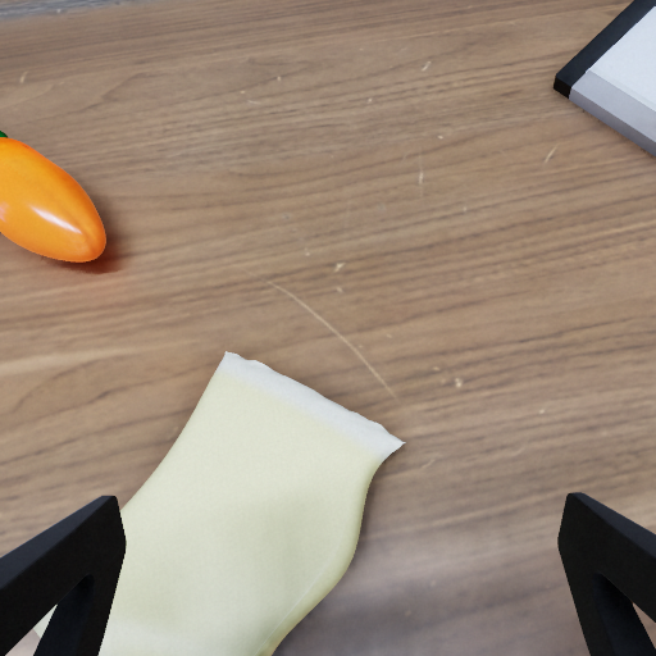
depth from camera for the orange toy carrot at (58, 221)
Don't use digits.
nine inches
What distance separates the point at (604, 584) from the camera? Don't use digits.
four inches
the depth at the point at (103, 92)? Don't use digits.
twelve inches
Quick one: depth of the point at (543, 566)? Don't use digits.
eight inches
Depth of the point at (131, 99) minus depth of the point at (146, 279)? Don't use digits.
two inches
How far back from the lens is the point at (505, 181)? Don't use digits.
eleven inches
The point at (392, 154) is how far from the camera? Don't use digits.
eleven inches
